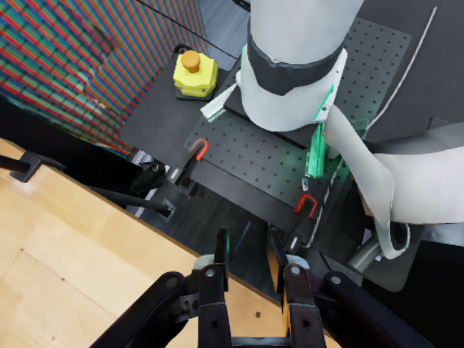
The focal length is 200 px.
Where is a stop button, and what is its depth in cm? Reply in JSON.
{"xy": [199, 72], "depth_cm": 40.1}
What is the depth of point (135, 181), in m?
1.183
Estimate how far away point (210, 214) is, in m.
1.204
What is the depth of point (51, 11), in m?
0.580
